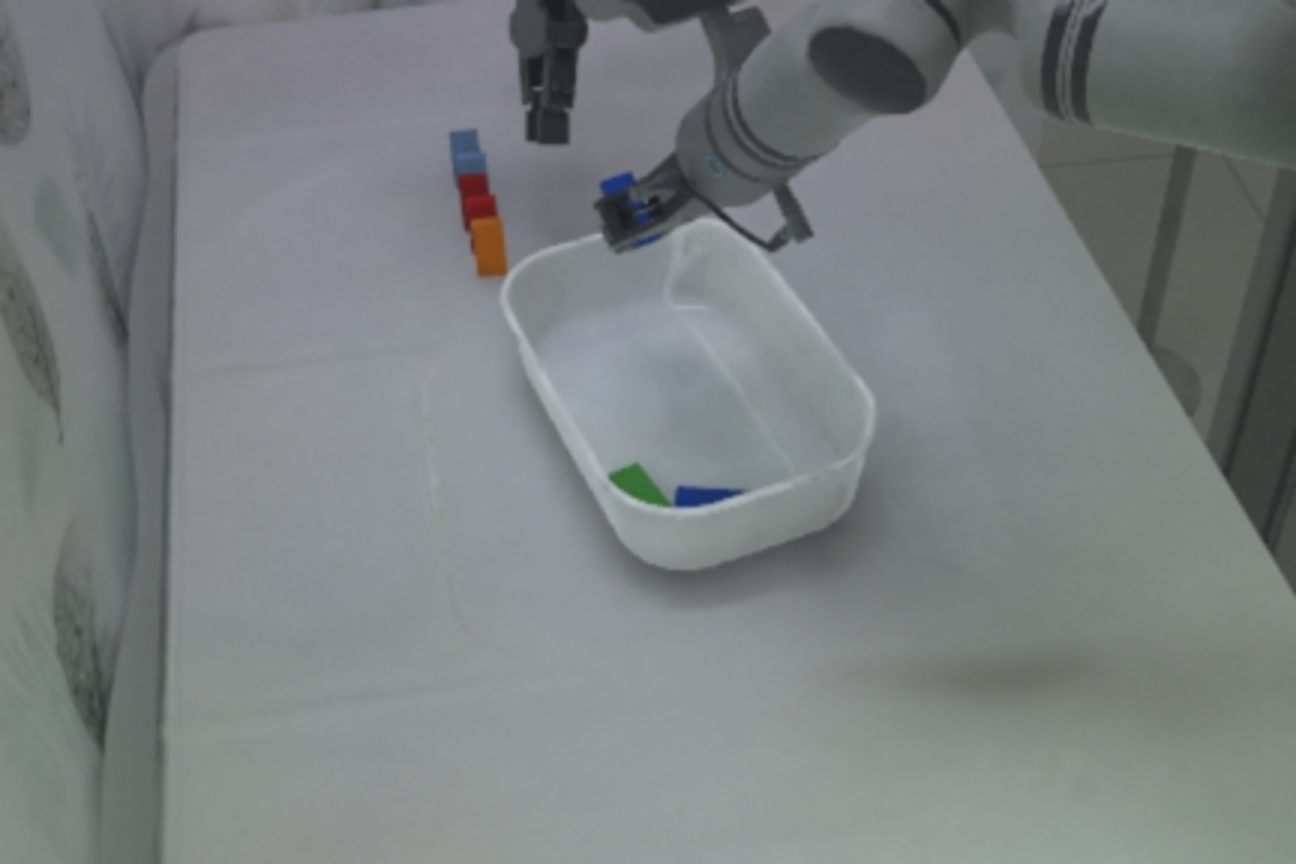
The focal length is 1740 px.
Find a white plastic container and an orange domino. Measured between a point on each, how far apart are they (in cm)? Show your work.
White plastic container: at (601, 352), depth ≈ 108.3 cm
Orange domino: at (490, 232), depth ≈ 112.0 cm
Offset in the image plane ≈ 10.7 cm
Depth offset = 112.0 − 108.3 = 3.7 cm
Straight-line distance = √(offset in the image plane² + depth offset²) = √(10.7² + 3.7²) = 11.3 cm
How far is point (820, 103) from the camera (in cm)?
72.7
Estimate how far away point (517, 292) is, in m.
1.050
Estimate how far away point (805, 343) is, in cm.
101.9
